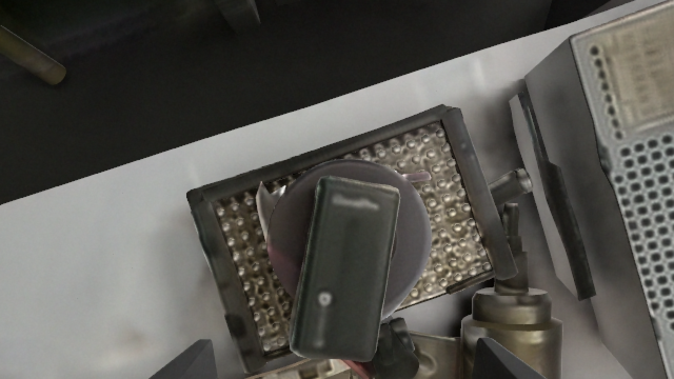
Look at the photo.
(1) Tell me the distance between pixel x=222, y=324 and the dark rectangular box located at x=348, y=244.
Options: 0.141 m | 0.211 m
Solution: 0.141 m
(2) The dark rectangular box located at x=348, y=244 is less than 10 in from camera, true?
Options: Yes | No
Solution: Yes
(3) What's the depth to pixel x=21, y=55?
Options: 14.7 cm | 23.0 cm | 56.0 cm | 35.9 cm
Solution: 56.0 cm
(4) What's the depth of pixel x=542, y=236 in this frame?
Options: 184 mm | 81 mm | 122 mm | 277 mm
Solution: 277 mm
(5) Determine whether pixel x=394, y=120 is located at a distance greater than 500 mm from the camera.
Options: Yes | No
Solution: No
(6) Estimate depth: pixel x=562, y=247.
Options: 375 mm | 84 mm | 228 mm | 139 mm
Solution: 228 mm
